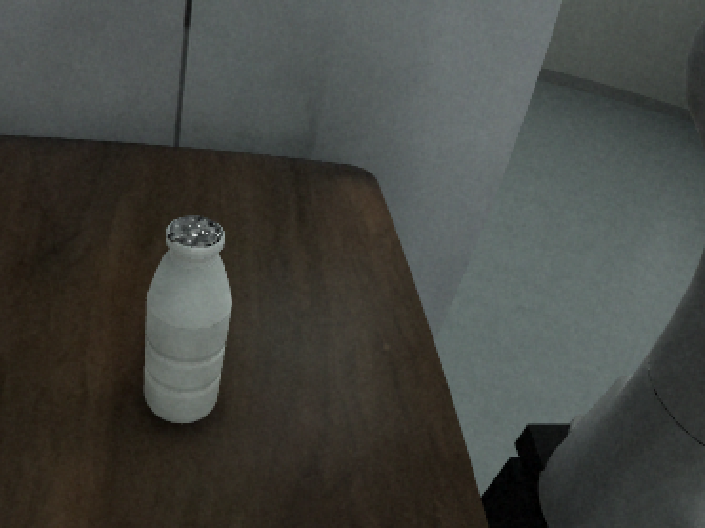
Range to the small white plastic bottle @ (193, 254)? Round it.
32 centimetres

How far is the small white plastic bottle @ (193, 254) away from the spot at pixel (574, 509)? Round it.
33 centimetres

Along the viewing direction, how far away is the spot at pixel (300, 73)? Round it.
65 centimetres

